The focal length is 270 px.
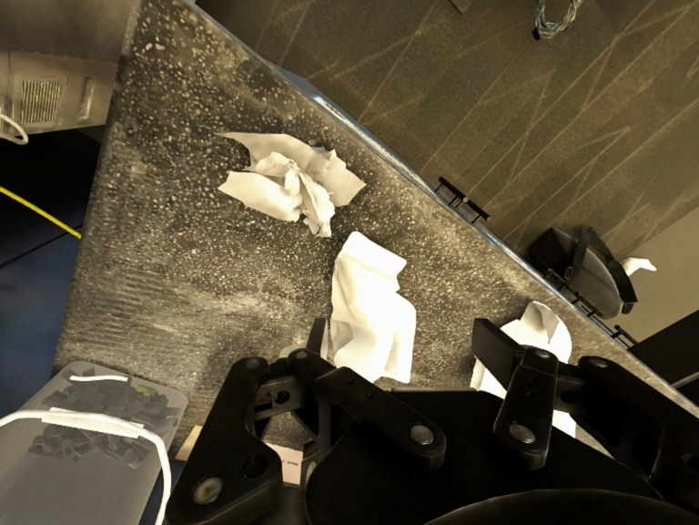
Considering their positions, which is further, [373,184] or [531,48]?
[531,48]

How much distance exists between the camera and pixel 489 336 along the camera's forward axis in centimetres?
14.0

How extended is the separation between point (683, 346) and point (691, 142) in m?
1.035

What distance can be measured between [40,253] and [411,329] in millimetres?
829

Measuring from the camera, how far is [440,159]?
1053 mm

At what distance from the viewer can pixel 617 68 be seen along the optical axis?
908 millimetres

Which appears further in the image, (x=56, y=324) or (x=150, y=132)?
(x=56, y=324)

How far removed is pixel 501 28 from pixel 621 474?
1.183m

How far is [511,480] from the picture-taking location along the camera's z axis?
0.063 m

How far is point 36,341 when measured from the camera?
49.3 centimetres

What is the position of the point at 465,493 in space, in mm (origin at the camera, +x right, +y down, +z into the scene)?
(26, 52, 60)

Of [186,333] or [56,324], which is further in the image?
[56,324]

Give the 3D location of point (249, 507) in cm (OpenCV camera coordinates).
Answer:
(-2.2, 5.3, 5.8)

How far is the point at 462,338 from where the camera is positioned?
0.340 meters

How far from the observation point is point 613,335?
0.710m

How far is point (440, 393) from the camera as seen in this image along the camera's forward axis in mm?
92

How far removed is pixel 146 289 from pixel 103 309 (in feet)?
0.210

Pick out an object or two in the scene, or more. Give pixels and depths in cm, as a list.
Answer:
- small crumpled white paper [290,192]: 17.4 cm
